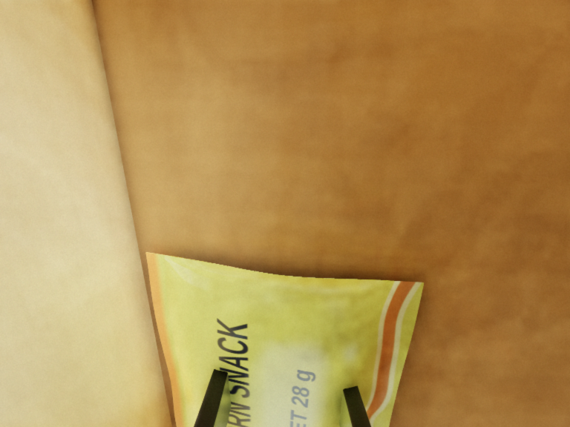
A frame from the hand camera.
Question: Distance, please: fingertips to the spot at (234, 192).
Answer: 9.2 centimetres

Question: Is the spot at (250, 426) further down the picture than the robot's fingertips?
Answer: yes

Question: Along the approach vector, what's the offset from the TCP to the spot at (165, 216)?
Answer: 1.6 centimetres

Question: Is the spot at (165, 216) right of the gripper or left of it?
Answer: left

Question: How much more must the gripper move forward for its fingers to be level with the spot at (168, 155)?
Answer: 1.5 centimetres

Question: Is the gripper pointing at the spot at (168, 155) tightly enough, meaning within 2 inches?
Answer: no

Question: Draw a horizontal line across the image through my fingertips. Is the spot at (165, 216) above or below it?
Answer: above

